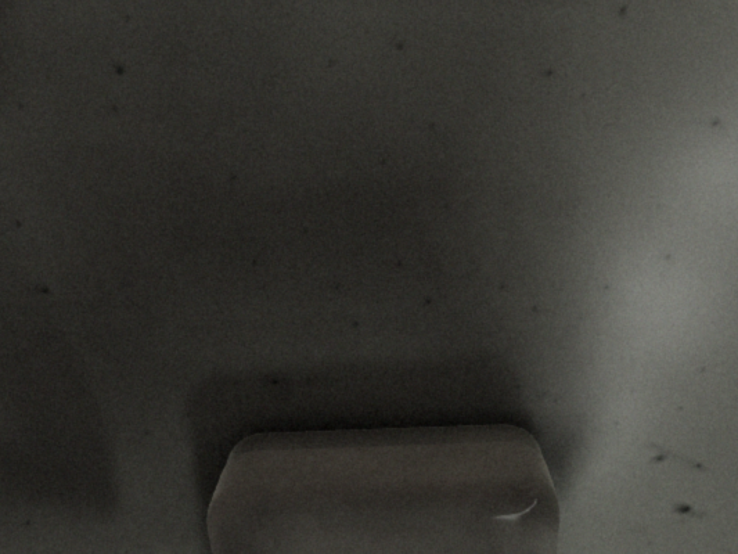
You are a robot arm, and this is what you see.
Comparing point (672, 175) with point (99, 493), the object at greater depth is point (99, 493).
In this image, the depth of point (687, 151) is roughly 0.085 m.
The picture puts point (442, 280) at a depth of 0.094 m.
Point (553, 333) lies at roughly 0.097 m from the camera.
Point (618, 114) appears at a camera distance of 0.084 m.
In camera coordinates, point (6, 92) has a depth of 0.086 m.
